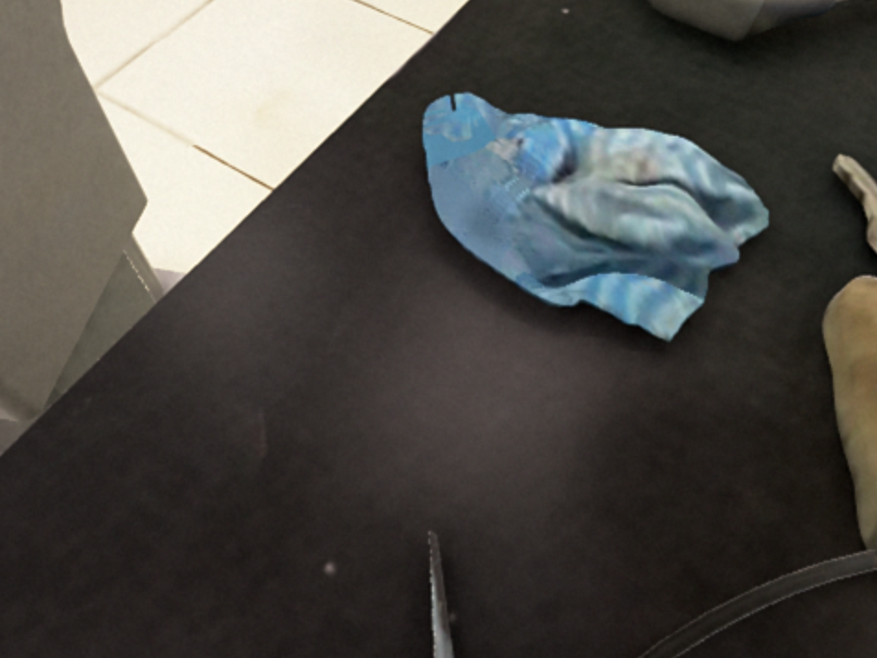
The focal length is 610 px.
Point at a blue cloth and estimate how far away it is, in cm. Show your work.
Position in the image: (541, 199)
Edges: (426, 163), (737, 259)
Span in the image = √((737 − 426)² + (259 − 163)²) = 325 px
Real span ≈ 8.6 cm
Distance = focal length × real span ÷ span in the image = 610 × 8.6 ÷ 325 = 16.1 cm
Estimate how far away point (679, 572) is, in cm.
12.8
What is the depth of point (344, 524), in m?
0.133
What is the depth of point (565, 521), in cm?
13.3
